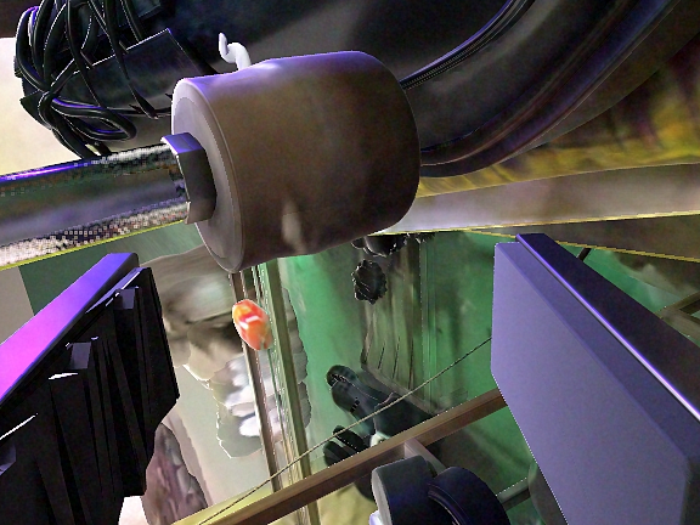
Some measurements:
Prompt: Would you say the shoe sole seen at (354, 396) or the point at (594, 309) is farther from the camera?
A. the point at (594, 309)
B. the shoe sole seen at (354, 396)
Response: B.

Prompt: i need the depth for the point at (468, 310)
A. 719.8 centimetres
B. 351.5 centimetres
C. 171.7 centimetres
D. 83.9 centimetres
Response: C.

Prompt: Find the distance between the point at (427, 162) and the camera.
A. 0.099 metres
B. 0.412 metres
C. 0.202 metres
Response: C.

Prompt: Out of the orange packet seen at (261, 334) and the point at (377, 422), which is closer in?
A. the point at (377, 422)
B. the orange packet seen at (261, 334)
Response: B.

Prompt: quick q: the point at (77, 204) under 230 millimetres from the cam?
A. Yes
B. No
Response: A.

